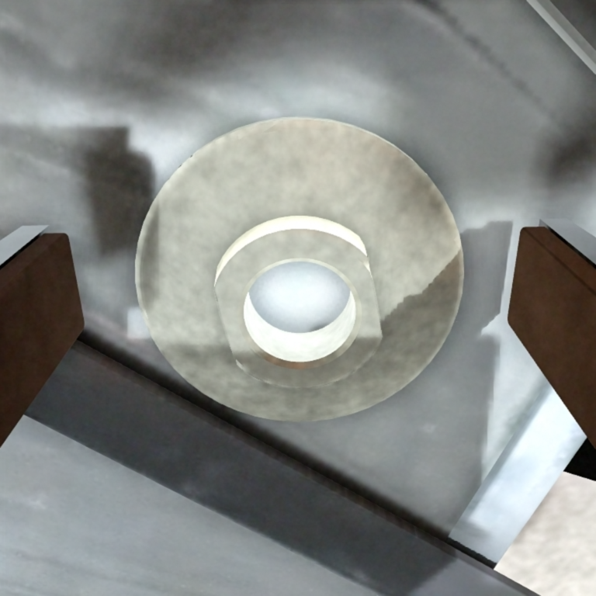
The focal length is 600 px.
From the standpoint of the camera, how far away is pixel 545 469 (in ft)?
0.418

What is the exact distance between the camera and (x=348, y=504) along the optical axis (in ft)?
0.377

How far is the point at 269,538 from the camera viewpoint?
11.9cm

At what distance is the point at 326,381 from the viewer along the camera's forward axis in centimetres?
9.1

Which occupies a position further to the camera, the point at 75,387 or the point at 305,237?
the point at 75,387

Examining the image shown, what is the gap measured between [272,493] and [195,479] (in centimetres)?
1.5

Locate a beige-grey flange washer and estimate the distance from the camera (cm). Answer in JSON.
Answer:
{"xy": [350, 204], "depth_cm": 8.6}

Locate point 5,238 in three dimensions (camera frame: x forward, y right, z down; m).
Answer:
(0.079, -0.039, -0.008)

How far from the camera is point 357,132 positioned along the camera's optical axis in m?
0.085

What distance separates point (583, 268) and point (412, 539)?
73 millimetres

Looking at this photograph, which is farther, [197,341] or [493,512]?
[493,512]

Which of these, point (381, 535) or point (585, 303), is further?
point (381, 535)

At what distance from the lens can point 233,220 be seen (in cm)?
8.7

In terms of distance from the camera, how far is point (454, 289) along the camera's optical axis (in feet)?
0.309

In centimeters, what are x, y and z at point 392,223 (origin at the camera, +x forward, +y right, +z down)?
(8.7, 1.4, -1.1)

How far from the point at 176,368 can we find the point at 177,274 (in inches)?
0.72

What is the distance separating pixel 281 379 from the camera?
0.091m
